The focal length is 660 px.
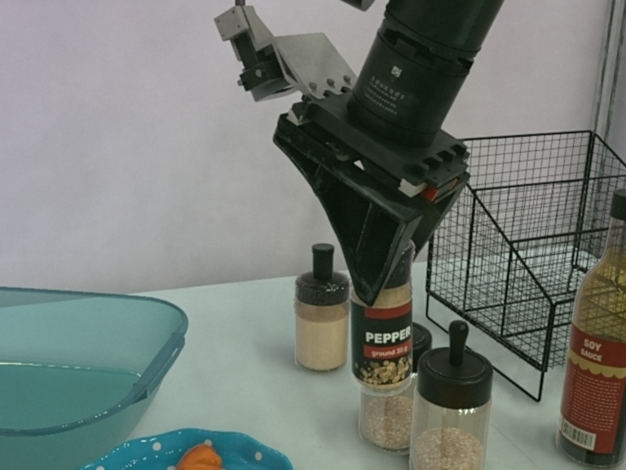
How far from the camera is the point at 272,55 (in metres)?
0.418

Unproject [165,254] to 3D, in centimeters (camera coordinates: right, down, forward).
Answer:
(-21.1, 2.7, 95.7)

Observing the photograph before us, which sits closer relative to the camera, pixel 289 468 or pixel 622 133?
pixel 289 468

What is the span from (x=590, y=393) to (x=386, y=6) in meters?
0.381

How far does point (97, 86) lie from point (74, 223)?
0.607ft

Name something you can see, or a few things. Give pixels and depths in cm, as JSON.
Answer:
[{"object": "small spice jar", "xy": [390, 332], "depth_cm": 42.5}, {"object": "soy sauce bottle", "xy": [592, 397], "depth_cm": 55.6}, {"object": "black wire basket", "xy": [548, 349], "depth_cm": 65.4}]

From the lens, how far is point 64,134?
86.7 cm

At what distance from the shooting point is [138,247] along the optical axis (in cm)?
94.2

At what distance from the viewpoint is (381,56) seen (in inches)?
14.15

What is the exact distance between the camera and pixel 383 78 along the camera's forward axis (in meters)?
0.361

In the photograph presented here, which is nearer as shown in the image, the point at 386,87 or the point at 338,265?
the point at 386,87

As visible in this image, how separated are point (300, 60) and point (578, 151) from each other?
0.858 metres

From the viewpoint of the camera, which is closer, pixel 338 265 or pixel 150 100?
pixel 150 100

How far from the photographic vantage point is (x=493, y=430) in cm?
63.3

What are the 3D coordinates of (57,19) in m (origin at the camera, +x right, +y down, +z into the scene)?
(-0.313, -0.265, 0.825)

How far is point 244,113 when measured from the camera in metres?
0.929

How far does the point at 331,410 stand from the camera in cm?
66.7

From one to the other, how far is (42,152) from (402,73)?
64.7 centimetres
